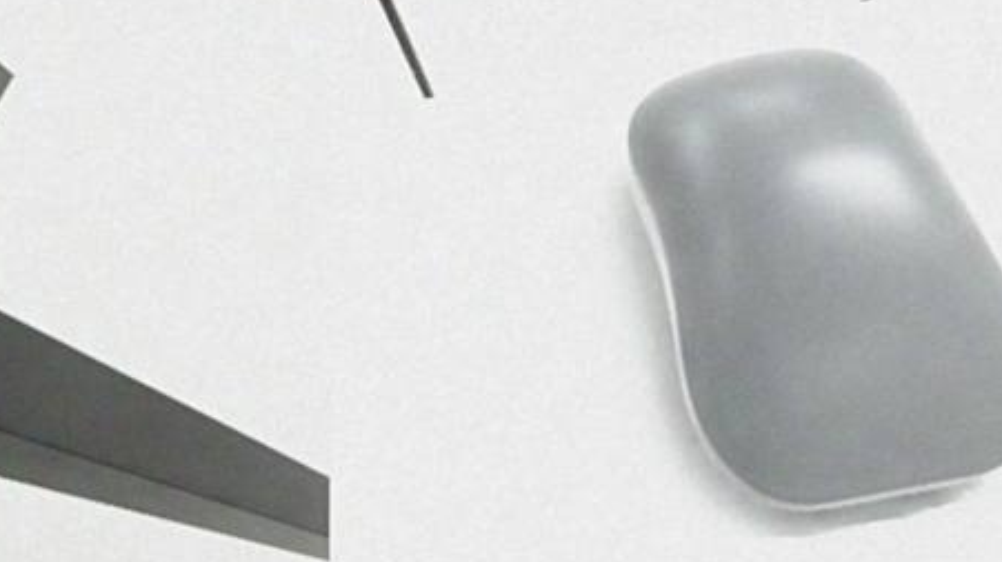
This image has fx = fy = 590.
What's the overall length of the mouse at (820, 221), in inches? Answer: 3.3 inches
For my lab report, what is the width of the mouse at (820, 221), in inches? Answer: 2.1 inches
